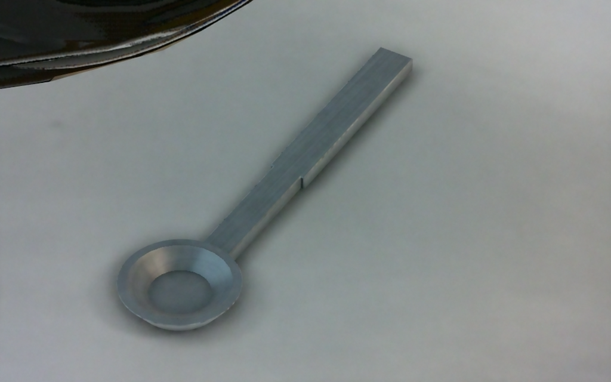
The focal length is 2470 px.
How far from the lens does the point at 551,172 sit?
622 mm

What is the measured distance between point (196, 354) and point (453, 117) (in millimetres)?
107

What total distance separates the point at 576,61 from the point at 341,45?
0.205 feet

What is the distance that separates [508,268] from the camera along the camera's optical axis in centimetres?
59.6

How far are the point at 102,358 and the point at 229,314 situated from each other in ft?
0.107

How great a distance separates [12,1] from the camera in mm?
174

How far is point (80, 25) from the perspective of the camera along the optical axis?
17.9cm

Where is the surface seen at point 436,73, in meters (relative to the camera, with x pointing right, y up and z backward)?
(0.035, 0.031, -0.652)

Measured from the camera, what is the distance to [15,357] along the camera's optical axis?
0.571m

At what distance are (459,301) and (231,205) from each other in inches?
2.53

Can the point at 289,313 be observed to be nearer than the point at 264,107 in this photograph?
Yes

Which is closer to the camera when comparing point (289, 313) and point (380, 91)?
point (289, 313)

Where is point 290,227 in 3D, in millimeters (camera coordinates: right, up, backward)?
(-4, -9, -606)

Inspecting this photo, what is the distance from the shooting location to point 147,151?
62.7 centimetres

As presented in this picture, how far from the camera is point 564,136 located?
0.633 metres

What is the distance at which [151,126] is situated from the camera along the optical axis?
2.080 ft

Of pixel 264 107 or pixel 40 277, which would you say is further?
pixel 264 107
